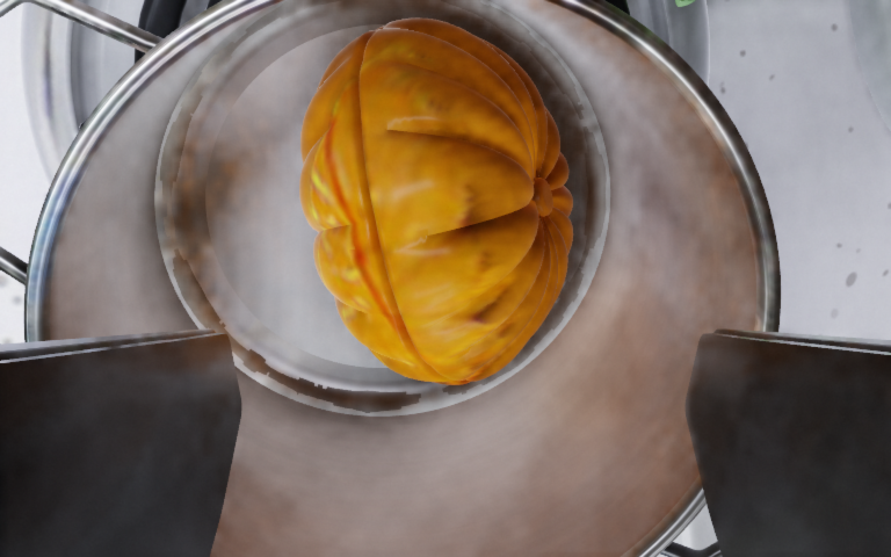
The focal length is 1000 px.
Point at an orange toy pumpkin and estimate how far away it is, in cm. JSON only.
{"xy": [446, 154], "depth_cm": 13.4}
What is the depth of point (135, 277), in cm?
16.0
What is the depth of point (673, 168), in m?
0.15
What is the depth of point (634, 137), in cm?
16.0
